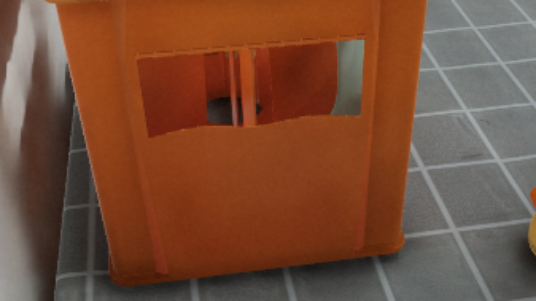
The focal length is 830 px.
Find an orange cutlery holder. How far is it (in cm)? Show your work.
Pixel: (174, 203)
Opposite edges: (73, 85), (417, 85)
Size in the image = 417 - 73 = 344 px
True size ≈ 12.4 cm
Depth = focal length * true size / size in the image = 830 * 12.4 / 344 = 29.9 cm
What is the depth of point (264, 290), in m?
0.339
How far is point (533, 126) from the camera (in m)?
0.436
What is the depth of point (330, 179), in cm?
32.4
